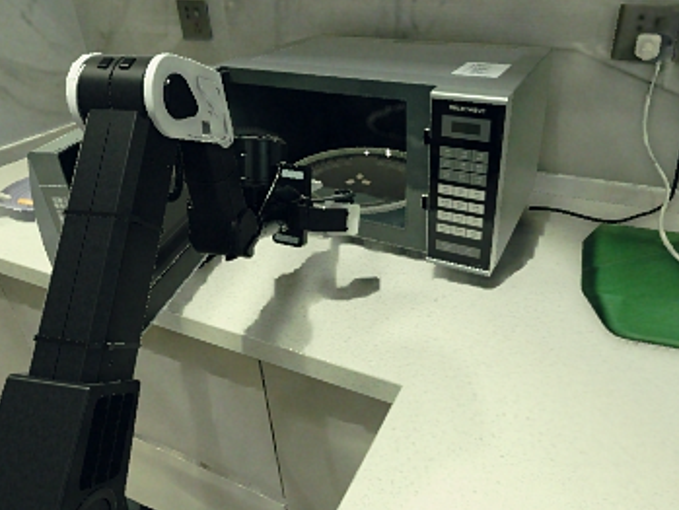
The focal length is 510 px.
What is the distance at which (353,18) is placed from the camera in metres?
1.03

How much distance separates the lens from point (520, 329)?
2.210 feet

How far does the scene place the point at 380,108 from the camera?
1.05 meters

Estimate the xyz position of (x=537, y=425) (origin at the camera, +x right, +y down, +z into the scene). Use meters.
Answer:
(0.213, 0.181, 0.546)

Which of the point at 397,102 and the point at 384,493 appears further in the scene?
the point at 397,102

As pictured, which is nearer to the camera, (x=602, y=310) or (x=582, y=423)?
(x=582, y=423)

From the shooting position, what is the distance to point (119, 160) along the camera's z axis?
369mm

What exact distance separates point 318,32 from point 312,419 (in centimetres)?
78.0

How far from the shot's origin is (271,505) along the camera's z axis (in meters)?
0.96

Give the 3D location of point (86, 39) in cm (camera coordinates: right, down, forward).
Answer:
(-68.0, -58.5, 141.0)

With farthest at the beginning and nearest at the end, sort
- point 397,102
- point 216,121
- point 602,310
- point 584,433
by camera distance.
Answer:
point 397,102, point 602,310, point 584,433, point 216,121

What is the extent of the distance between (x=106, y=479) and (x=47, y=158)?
30.9cm

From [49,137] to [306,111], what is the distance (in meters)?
0.77

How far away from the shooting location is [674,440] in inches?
20.33

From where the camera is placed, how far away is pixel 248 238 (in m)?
0.56

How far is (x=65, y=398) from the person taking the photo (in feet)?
1.13

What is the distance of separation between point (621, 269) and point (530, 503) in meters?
0.43
